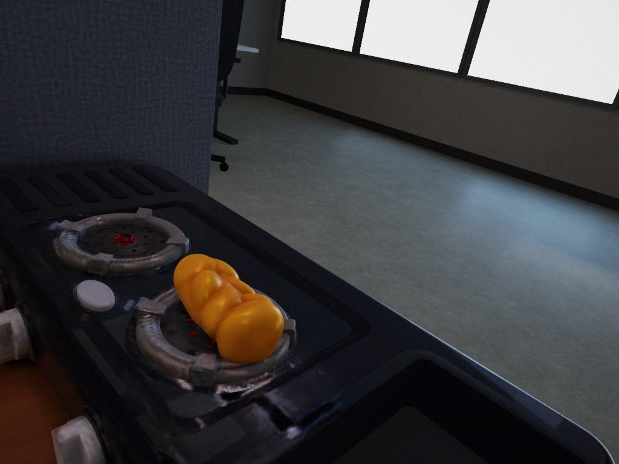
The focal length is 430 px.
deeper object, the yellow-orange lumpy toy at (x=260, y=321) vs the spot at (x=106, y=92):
spot at (x=106, y=92)
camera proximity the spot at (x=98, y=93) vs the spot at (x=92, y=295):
spot at (x=92, y=295)
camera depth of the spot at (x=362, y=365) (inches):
9.1
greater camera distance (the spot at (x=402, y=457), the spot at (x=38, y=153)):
spot at (x=38, y=153)
